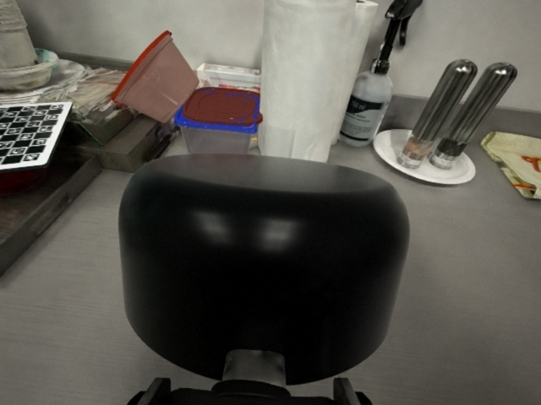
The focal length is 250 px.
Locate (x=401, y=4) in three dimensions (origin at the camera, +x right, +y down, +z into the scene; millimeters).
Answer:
(235, -357, 454)

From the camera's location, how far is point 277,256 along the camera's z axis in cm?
12.1

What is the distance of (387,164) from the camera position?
586 millimetres

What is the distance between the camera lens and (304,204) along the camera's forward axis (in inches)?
5.11

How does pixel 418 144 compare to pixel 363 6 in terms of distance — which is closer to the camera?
pixel 363 6

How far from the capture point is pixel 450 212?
0.487 metres

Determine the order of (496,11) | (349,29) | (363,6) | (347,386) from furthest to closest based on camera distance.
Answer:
(496,11) → (363,6) → (349,29) → (347,386)

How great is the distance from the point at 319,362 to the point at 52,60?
75.6cm

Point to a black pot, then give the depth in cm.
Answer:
(265, 298), 12.4 cm

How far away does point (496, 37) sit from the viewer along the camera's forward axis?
54.6cm

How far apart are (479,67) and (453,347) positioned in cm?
62.4

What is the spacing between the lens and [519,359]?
0.306 m

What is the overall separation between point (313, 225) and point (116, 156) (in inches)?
18.41

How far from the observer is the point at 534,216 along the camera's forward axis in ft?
1.641

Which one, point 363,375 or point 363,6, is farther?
point 363,6

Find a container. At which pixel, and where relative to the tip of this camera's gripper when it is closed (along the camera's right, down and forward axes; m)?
(166, 94), offset (-0.189, -0.302, 0.346)

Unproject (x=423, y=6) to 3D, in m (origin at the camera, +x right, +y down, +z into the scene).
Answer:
(0.318, -0.407, 0.522)

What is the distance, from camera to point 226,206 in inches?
4.99

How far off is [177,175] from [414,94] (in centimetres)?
69.6
